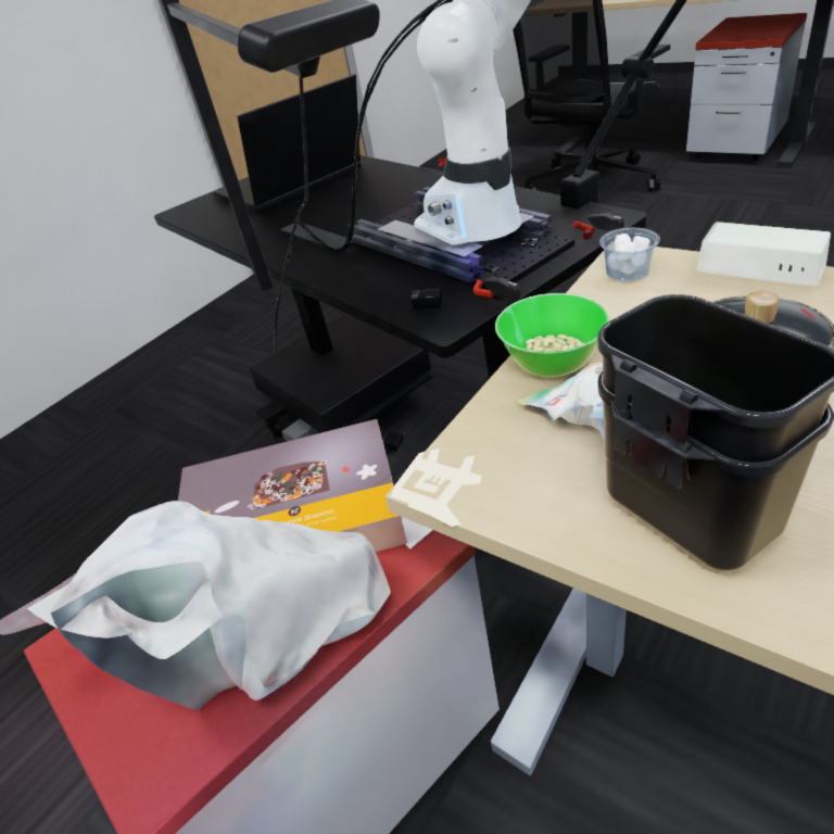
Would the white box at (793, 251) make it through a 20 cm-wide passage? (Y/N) Y
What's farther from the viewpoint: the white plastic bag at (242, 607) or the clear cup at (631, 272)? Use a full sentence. As for the white plastic bag at (242, 607) and the clear cup at (631, 272), the farther away is the clear cup.
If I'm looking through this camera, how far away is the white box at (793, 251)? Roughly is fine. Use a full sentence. The scene depth at the white box at (793, 251) is 100 cm.
